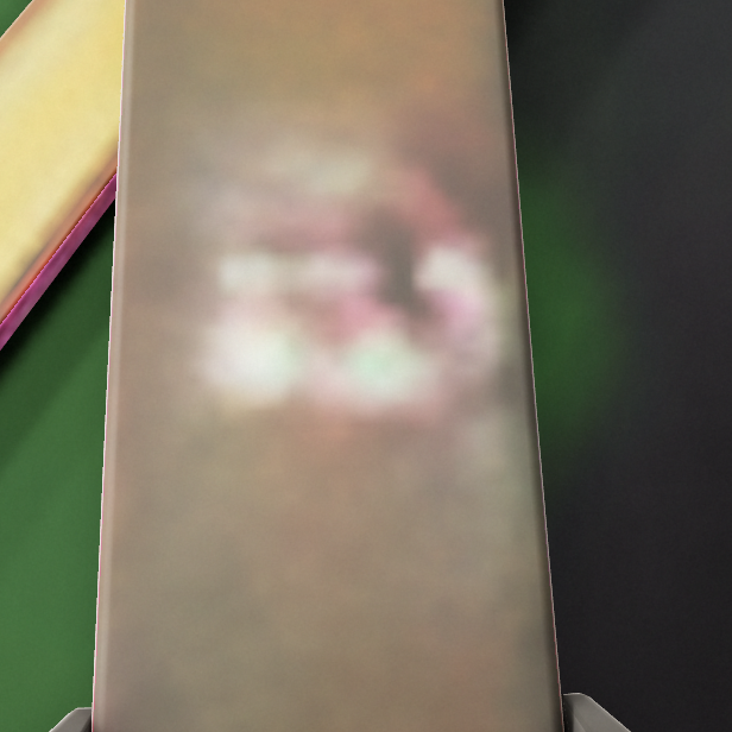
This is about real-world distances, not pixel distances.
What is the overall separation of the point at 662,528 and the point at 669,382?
27 millimetres

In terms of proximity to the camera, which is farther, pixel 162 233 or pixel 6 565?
pixel 6 565

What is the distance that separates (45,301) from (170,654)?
83 millimetres

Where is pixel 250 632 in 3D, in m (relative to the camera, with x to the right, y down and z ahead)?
(-0.013, 0.029, 0.100)

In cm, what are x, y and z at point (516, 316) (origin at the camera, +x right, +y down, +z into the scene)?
(1.8, -0.6, 11.1)

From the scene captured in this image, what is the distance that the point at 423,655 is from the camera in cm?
10.0

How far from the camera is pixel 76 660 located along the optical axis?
0.145 m

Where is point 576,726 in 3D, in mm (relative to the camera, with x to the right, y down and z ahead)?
(23, 39, 98)

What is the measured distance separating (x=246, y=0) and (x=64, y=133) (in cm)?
5.4

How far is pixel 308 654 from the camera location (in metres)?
0.099

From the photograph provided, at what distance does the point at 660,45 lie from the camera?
0.610 ft

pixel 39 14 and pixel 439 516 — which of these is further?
pixel 39 14

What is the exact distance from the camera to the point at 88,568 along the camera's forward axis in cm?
14.9

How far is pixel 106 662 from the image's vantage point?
3.87 inches

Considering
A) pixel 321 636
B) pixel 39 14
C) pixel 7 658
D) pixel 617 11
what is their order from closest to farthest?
1. pixel 321 636
2. pixel 7 658
3. pixel 39 14
4. pixel 617 11

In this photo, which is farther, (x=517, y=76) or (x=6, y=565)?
(x=517, y=76)

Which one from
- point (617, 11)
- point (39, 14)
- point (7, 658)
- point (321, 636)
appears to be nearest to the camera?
point (321, 636)

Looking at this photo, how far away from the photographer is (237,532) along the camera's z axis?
10.2cm

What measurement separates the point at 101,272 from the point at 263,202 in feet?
0.197

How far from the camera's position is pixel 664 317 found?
170 mm

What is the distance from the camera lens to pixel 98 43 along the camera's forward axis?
0.165 metres

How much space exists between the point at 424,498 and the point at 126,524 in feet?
0.111

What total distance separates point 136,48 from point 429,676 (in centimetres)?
8.6
